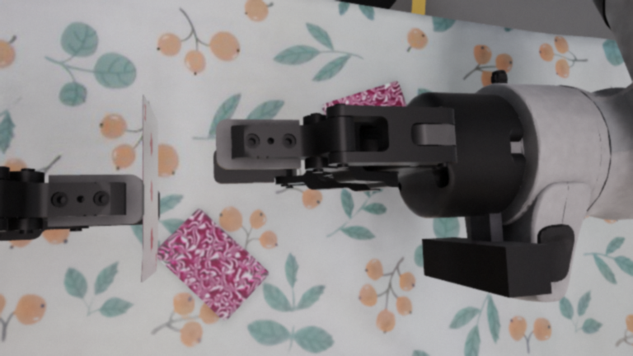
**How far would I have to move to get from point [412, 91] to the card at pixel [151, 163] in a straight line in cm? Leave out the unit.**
30.7

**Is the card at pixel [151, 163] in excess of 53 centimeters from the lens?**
no

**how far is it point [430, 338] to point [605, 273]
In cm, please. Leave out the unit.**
22.1

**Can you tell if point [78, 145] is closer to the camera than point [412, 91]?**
yes

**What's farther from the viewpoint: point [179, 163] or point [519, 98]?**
point [179, 163]

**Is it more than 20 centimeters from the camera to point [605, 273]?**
yes

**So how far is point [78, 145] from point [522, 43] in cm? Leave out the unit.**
46.8

